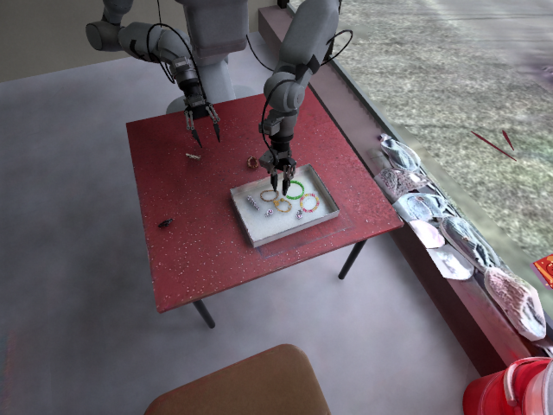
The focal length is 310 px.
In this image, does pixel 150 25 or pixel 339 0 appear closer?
pixel 339 0

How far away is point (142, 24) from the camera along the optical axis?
96.5 cm

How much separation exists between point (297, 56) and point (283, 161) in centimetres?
26.8

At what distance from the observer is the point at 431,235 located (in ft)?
4.625

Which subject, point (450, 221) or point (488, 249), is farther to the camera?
point (450, 221)

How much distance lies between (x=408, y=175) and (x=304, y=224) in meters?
0.812

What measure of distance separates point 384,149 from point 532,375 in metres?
1.120

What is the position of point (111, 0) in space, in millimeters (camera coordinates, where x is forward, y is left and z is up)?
(950, 511, 639)

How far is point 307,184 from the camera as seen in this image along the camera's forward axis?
106.2cm

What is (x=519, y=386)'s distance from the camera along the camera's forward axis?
93.3cm

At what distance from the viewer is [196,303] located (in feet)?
3.375

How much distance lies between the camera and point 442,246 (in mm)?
1372

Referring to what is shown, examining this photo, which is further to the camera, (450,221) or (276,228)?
(450,221)

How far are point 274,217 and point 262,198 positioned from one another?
3.17 inches

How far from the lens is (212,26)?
40.76 inches

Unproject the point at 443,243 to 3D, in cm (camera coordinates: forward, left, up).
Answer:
(140.0, -76.1, -16.3)

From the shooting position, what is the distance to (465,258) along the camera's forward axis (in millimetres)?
1340
